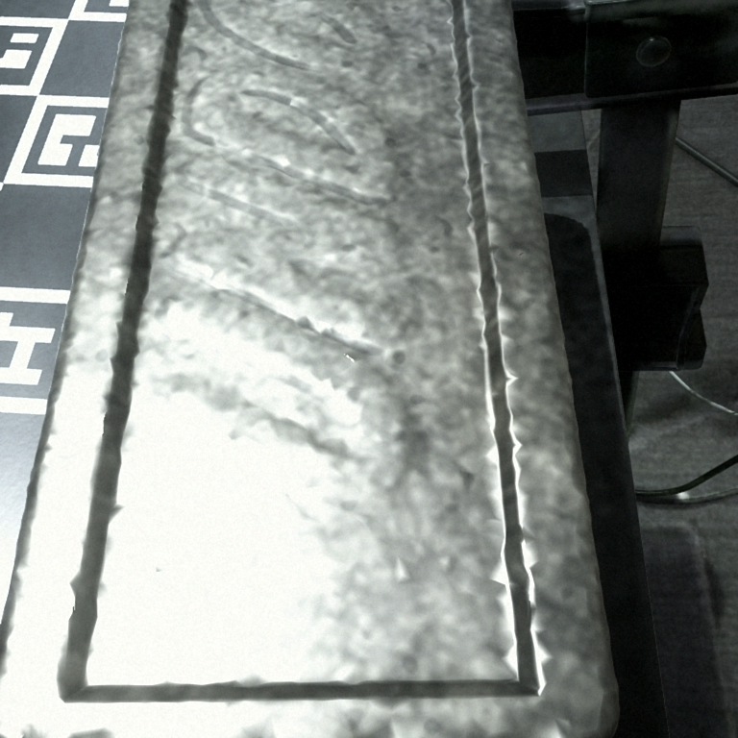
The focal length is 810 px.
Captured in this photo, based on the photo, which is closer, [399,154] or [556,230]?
[399,154]

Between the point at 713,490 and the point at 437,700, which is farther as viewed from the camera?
the point at 713,490

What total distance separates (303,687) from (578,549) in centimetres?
2.5

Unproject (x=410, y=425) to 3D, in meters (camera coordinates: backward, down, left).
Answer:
(-0.076, 0.005, -0.004)

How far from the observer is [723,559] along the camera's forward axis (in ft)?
2.834

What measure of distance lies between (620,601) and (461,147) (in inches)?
3.27

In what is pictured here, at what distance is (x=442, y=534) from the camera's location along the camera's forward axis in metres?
0.070

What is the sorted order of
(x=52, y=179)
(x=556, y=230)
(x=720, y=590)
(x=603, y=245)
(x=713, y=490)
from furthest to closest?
1. (x=713, y=490)
2. (x=720, y=590)
3. (x=603, y=245)
4. (x=556, y=230)
5. (x=52, y=179)

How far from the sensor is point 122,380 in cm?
7.8

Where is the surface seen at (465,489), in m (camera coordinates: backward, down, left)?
(-0.073, 0.011, -0.009)

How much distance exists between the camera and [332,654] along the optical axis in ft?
0.215

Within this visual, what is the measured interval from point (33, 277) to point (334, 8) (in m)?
0.058

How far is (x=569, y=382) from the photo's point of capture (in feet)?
0.252

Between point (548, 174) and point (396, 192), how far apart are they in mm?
109

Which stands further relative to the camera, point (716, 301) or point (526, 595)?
point (716, 301)

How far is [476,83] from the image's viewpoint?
0.317 ft

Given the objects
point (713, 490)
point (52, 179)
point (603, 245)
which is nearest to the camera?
point (52, 179)

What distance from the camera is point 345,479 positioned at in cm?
7.3

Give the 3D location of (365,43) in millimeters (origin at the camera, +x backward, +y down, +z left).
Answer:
(-102, -41, 0)

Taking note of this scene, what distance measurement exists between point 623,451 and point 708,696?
2.547 ft

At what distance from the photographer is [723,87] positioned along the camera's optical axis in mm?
161

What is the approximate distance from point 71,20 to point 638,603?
14.4 cm

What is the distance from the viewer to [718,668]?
812mm
